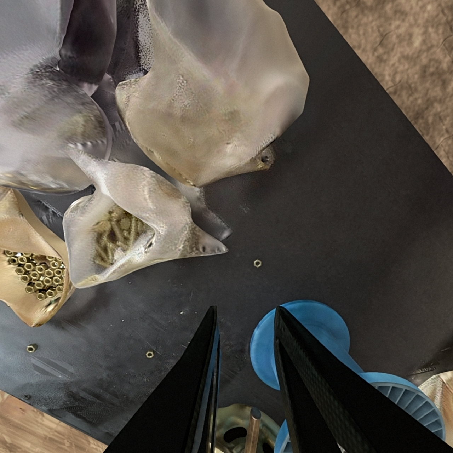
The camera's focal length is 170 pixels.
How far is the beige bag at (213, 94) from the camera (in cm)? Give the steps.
True size ≈ 14.9 cm
Edges: (114, 94), (306, 94)
Apparent size = 306 − 114 = 192 px
Distance from the camera = focal length × true size / apparent size = 170 × 14.9 / 192 = 13.2 cm
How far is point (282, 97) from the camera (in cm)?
12.6
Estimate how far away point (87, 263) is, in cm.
13.6
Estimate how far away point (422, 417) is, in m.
0.117
